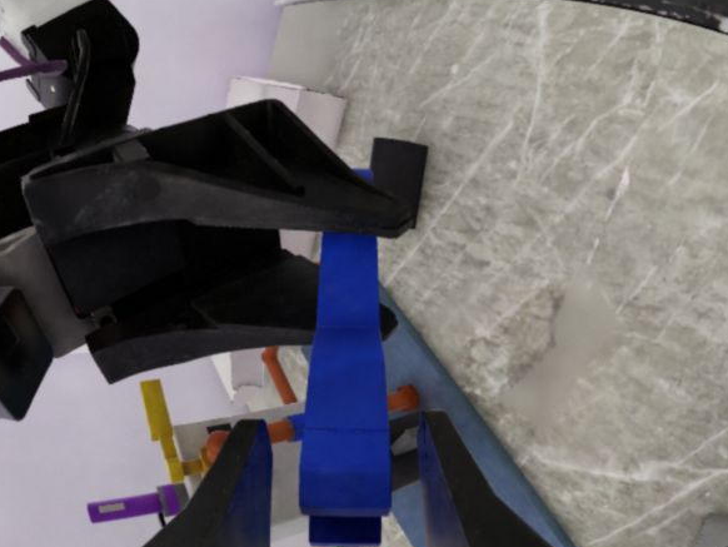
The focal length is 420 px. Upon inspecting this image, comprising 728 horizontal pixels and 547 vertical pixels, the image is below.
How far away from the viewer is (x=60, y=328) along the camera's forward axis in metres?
0.15

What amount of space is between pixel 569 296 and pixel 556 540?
18.0 cm

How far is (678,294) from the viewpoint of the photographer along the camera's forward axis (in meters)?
0.19

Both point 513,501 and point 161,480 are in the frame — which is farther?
point 161,480

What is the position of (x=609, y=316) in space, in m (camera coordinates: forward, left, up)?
(0.232, -0.156, -0.026)

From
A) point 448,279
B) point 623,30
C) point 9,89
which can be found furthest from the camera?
point 9,89

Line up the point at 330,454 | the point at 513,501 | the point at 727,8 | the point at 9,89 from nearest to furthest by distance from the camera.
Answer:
the point at 330,454 → the point at 727,8 → the point at 513,501 → the point at 9,89

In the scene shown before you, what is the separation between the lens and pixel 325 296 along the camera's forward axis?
0.355 feet

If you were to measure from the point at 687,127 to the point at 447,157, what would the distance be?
0.647 ft

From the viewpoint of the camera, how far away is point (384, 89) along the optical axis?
15.77 inches

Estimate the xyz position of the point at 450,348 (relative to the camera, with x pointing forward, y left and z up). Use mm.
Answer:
(345, -74, -63)

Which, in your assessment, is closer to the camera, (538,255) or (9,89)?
(538,255)

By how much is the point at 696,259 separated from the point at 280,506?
339 mm

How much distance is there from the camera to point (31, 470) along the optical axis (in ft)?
1.50

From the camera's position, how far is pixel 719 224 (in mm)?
172

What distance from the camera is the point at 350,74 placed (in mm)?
447

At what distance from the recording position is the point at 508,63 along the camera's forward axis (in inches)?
11.05

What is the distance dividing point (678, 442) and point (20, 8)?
1.588ft

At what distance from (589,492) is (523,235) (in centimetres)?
19.1

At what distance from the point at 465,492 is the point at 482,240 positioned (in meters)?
0.28

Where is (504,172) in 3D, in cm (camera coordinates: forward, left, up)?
(29.4, -10.5, 7.6)

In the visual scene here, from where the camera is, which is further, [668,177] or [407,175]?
[407,175]

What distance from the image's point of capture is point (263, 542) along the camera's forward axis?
0.07 meters
